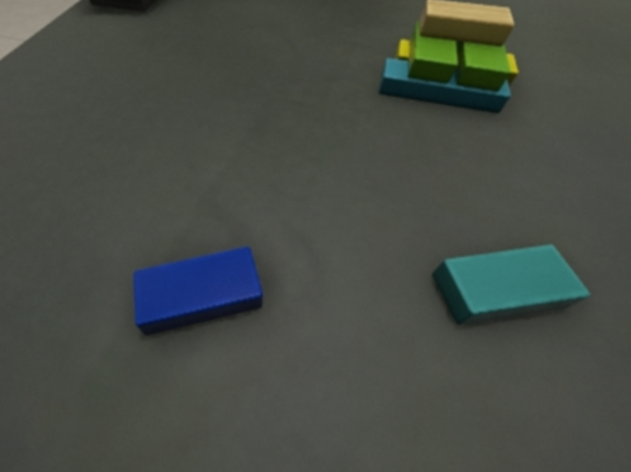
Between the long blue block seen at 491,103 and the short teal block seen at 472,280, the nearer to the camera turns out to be the short teal block.
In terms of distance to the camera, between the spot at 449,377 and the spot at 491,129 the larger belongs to the spot at 491,129.
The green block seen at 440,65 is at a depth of 24.3 centimeters.
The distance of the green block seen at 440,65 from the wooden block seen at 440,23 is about 3.3 centimeters.
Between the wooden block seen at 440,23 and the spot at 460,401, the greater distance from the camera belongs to the wooden block seen at 440,23.
